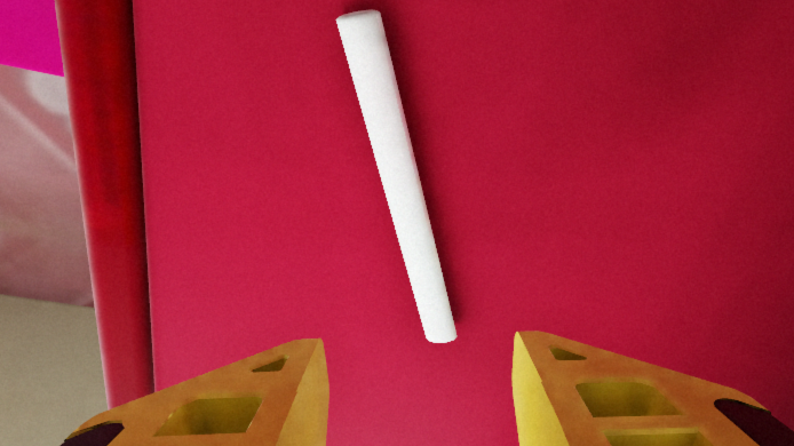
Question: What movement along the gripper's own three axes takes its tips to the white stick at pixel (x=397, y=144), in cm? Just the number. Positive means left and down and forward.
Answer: (+0.4, -3.1, +2.3)

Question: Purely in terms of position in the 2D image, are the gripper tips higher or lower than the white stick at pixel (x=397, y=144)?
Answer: lower

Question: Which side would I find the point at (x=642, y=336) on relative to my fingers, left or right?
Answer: right

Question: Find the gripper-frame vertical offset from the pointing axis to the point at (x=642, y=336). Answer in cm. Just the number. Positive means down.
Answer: +2.8

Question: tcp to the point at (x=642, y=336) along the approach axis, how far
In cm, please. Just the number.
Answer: 3.2

